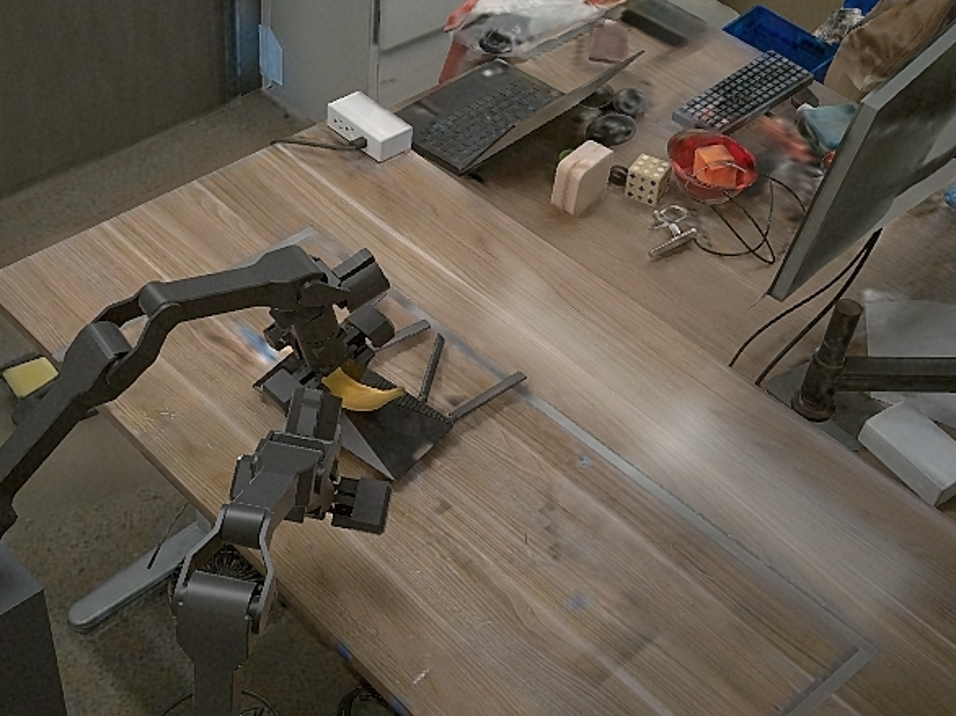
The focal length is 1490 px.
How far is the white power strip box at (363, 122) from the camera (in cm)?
264.7
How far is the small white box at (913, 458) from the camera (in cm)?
216.3
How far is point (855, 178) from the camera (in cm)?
195.4
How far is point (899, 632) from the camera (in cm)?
181.0
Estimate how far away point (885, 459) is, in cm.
205.5
